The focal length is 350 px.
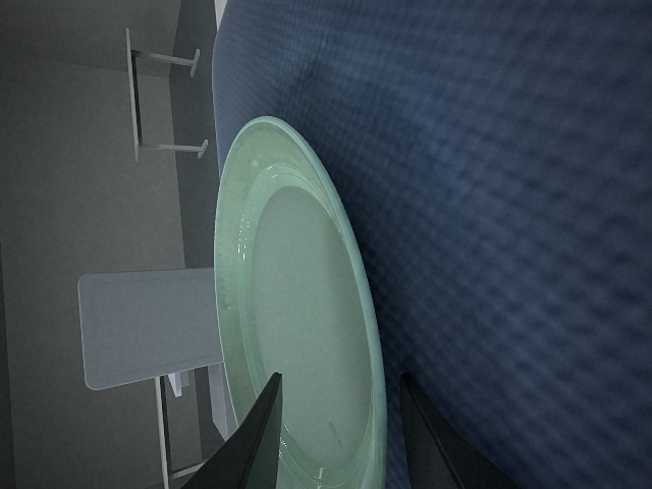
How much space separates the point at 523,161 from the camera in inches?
2.99

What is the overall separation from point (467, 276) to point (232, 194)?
0.547 ft

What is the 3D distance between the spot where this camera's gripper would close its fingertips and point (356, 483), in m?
0.040

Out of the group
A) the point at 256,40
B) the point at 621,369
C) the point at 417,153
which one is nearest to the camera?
the point at 621,369

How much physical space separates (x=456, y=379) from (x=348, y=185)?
0.077 m

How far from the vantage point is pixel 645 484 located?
0.061 meters

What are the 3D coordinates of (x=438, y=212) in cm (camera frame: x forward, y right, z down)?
(9.8, 3.2, -0.9)

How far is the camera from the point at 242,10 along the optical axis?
0.768 ft

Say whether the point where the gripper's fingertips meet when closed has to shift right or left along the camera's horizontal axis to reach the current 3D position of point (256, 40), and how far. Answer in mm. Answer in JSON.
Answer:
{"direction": "left", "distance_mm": 48}

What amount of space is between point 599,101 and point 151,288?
4.633ft

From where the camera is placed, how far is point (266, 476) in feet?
0.293

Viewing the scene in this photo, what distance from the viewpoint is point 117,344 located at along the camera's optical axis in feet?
3.993

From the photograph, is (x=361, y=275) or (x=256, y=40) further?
(x=256, y=40)

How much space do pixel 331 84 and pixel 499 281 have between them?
0.103 meters

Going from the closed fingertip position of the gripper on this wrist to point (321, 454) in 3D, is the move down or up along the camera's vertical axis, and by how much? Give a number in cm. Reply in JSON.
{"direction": "down", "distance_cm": 5.2}

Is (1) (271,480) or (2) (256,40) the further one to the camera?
(2) (256,40)

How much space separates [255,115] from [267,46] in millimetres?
42

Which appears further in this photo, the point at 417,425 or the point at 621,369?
the point at 417,425

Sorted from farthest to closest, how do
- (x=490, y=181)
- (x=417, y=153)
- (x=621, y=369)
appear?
(x=417, y=153) > (x=490, y=181) > (x=621, y=369)

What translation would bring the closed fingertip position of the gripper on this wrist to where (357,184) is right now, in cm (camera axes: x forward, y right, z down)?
(1.6, 0.7, -7.0)

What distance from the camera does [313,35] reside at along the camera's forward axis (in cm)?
15.3

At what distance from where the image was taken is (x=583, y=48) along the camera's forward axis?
6.5 centimetres

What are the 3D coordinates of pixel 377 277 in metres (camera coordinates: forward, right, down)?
(0.125, 0.018, 0.012)

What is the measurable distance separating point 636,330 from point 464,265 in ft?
0.121

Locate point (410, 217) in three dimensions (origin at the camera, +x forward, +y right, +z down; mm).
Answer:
(108, 26, -8)

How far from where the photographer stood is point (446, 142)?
0.094 metres

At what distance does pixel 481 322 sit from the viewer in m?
0.088
